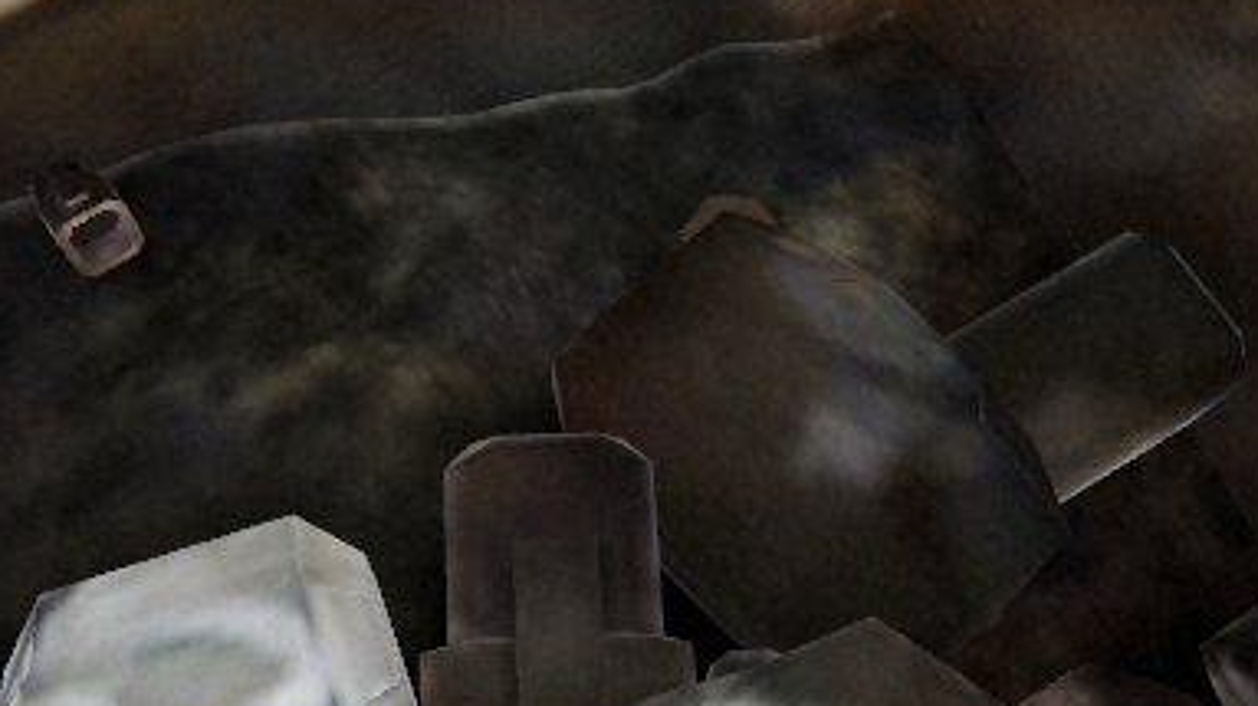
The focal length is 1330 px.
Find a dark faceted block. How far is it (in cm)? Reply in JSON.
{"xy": [806, 362], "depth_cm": 14.7}
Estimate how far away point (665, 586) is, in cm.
19.0
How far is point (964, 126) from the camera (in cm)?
26.1
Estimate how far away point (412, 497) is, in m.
0.176
